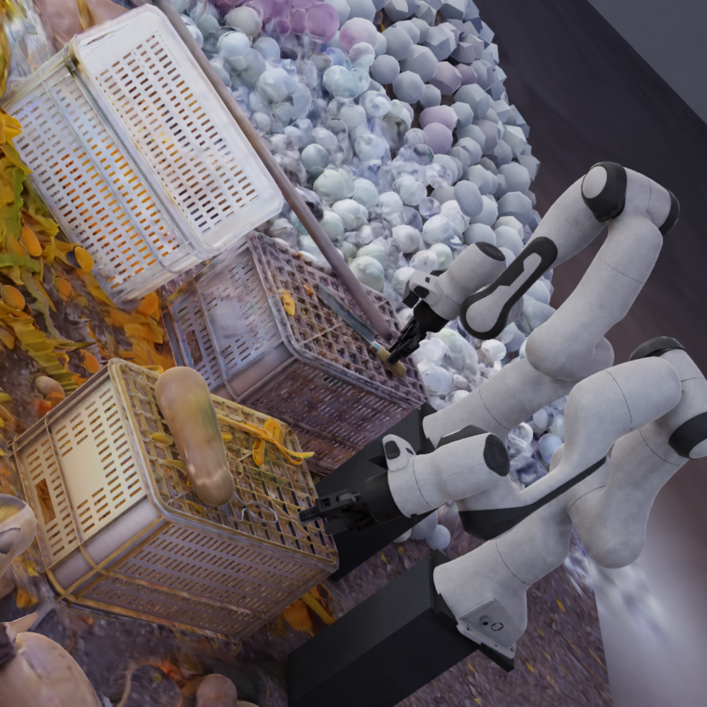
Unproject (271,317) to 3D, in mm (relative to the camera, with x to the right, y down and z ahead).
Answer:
(-168, -74, 4039)

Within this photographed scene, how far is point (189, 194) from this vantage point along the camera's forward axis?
434.6cm

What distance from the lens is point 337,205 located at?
5034 millimetres

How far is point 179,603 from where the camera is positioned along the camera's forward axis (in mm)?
3518

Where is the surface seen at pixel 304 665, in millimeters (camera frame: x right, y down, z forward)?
(-95, 598, 3769)

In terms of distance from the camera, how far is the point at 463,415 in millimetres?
3958

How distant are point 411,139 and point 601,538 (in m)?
2.096

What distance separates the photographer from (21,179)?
3.945m

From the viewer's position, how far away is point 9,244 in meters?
3.868

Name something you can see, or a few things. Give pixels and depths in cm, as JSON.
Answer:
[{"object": "white crate", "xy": [131, 23], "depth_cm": 420.8}, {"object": "squash", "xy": [195, 431], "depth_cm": 335.9}]

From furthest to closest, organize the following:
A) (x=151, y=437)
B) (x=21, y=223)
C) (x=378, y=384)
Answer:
(x=378, y=384) > (x=21, y=223) > (x=151, y=437)

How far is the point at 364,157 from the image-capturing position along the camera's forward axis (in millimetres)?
5245

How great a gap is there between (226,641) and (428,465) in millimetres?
793

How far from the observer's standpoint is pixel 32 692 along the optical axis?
3.017 m

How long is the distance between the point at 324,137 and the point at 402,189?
0.817ft

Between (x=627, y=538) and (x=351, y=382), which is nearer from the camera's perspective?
(x=627, y=538)

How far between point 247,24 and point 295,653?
197.6 centimetres

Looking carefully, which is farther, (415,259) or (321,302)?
(415,259)
